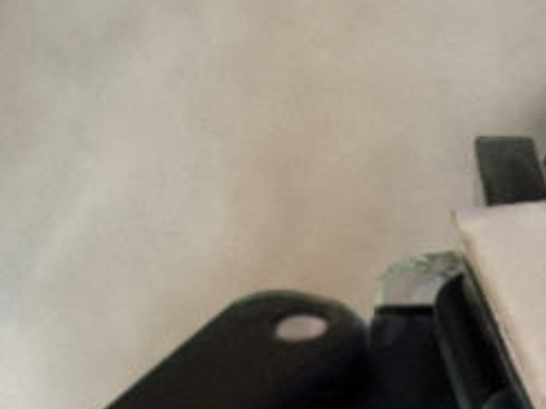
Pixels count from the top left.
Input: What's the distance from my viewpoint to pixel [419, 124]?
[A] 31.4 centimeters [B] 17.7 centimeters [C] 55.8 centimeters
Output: B
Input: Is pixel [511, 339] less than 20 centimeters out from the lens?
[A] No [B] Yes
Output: B
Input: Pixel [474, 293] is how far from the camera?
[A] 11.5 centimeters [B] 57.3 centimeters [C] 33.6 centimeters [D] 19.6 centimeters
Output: A
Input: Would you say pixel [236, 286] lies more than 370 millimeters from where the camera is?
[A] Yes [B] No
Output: B
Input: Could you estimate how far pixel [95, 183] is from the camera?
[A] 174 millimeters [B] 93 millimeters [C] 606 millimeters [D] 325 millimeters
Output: A
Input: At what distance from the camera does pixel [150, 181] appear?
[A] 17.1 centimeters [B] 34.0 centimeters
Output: A
